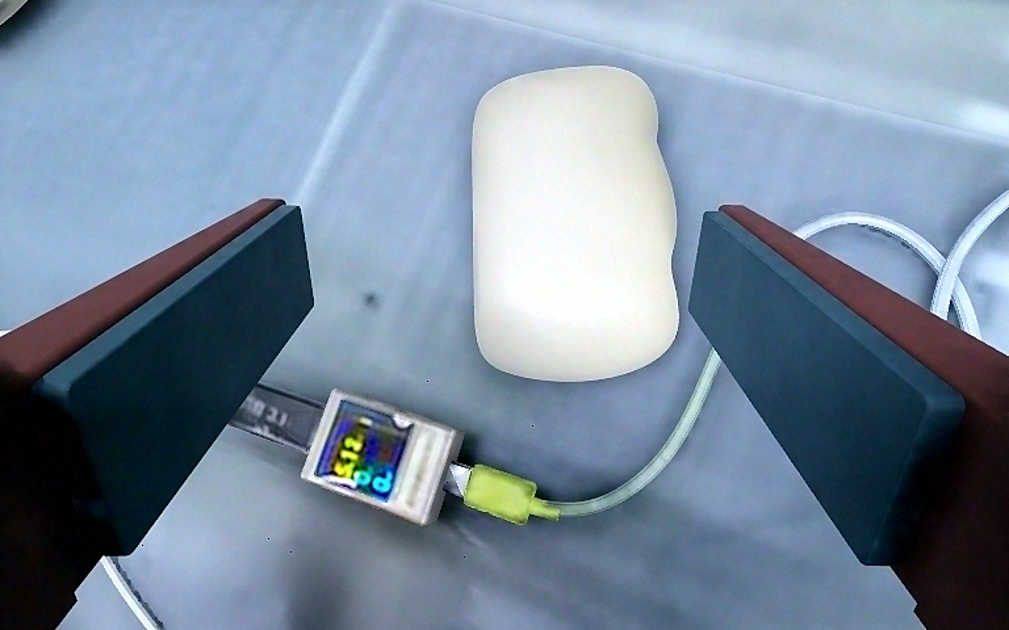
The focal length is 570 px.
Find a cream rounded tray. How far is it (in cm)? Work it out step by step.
Position in the image: (548, 311)
Edges: (570, 67), (578, 381)
Span in the image = √((578 − 570)² + (381 − 67)²) = 314 px
Real span ≈ 9.1 cm
Distance = focal length × real span / span in the image = 570 × 9.1 / 314 = 16.5 cm
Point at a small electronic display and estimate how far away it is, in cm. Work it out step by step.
Position in the image: (402, 462)
Edges: (326, 489), (358, 395)
Span in the image = √((358 − 326)² + (489 − 395)²) = 99 px
Real span ≈ 2.7 cm
Distance = focal length × real span / span in the image = 570 × 2.7 / 99 = 15.5 cm
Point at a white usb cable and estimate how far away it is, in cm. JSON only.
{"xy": [486, 496], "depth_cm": 15.2}
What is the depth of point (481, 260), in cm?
16.2
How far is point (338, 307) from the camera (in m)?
0.180
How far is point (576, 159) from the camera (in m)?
0.158
